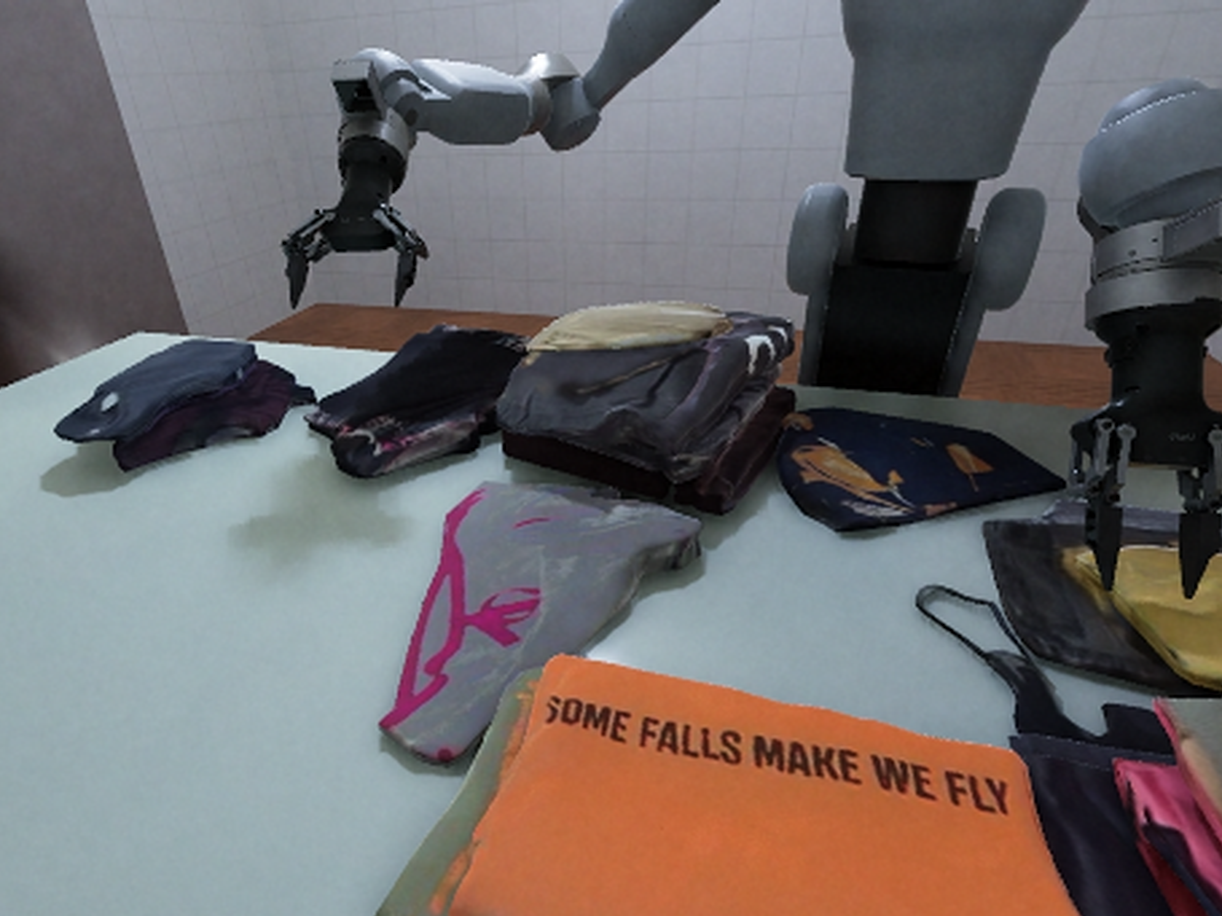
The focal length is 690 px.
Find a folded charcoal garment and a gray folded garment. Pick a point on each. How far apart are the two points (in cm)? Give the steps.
Folded charcoal garment: pixel (670, 415), depth ≈ 63.4 cm
Gray folded garment: pixel (517, 605), depth ≈ 54.8 cm
Offset in the image plane ≈ 21.2 cm
Depth offset = 63.4 - 54.8 = 8.6 cm
Straight-line distance = √(offset in the image plane² + depth offset²) = √(21.2² + 8.6²) = 22.9 cm
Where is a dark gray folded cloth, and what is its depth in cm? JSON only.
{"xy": [1056, 627], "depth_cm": 49.7}
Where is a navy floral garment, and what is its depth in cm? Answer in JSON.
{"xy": [812, 458], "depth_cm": 71.2}
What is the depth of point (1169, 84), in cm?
47.5
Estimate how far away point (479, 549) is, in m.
0.615
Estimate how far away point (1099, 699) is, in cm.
45.6
